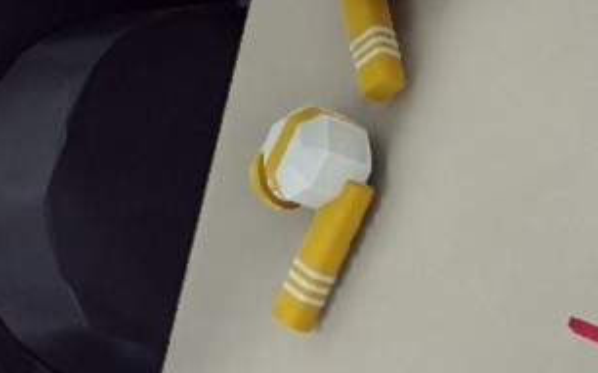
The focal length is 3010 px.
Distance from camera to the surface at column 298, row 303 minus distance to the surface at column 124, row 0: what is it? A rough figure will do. about -26 cm
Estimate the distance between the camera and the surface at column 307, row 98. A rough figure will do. about 46 cm
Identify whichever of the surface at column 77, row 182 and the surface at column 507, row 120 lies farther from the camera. the surface at column 77, row 182
